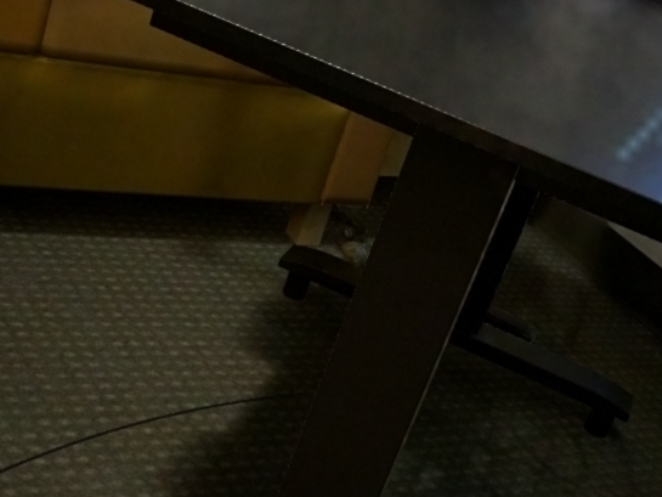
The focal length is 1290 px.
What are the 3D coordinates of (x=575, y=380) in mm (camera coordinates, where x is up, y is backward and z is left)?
(-211, -2063, -390)

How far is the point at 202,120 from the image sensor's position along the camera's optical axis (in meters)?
2.101

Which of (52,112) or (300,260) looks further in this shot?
(300,260)

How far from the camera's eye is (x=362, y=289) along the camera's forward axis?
1.012 m

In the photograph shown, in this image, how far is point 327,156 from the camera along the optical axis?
226.4 centimetres

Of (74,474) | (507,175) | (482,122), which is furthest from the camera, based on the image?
(74,474)

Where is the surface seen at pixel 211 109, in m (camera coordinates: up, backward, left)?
(0.225, -2.099, 0.193)

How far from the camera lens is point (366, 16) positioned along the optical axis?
1.016 m

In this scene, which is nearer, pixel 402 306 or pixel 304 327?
pixel 402 306

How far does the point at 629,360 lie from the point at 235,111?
87.4cm

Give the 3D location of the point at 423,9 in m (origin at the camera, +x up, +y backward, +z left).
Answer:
(0.203, -1.097, -0.078)

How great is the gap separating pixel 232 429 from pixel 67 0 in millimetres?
663

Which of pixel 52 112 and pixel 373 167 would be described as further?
pixel 373 167

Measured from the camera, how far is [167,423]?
5.731 ft

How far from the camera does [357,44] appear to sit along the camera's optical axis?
0.939 metres

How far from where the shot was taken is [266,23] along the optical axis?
0.912 meters

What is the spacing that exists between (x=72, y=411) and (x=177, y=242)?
573mm

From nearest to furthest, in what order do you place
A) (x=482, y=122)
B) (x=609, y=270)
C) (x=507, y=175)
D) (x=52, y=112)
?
(x=482, y=122)
(x=507, y=175)
(x=52, y=112)
(x=609, y=270)

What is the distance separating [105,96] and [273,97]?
0.297 metres

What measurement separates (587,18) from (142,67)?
0.900 m

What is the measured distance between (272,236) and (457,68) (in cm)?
141.8

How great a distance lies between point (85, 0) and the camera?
6.184ft

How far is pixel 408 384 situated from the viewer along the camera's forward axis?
3.372 ft
